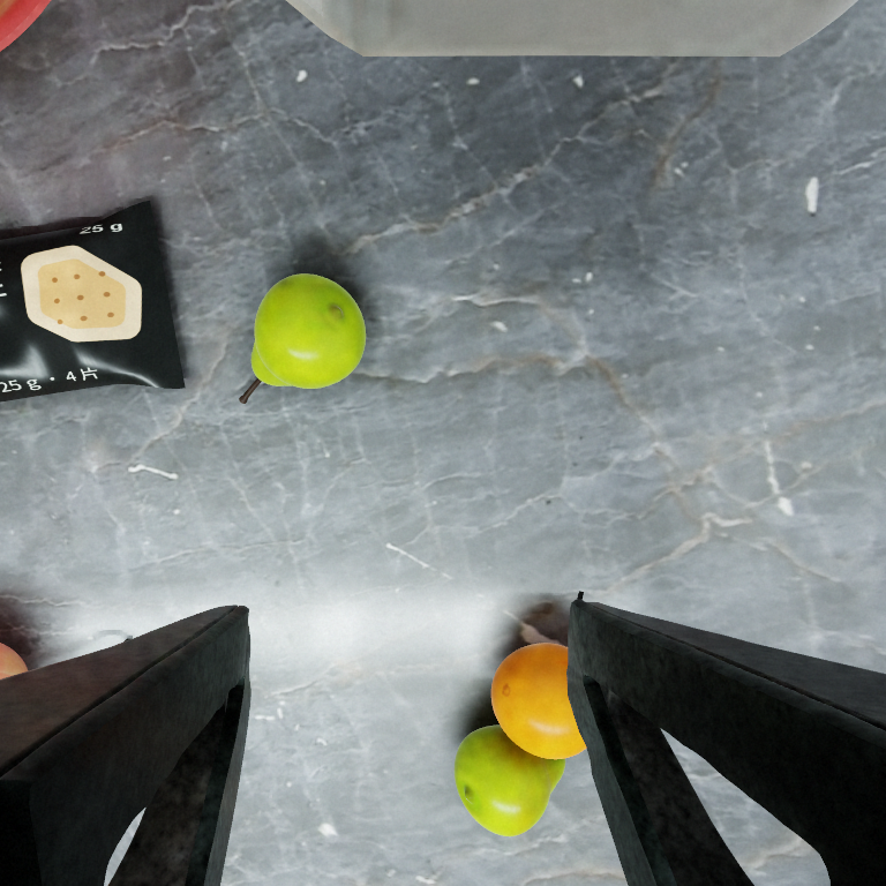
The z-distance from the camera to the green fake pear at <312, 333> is 16.2 cm.
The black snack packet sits 18.5 cm from the camera.
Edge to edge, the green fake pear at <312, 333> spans 2.9 cm.
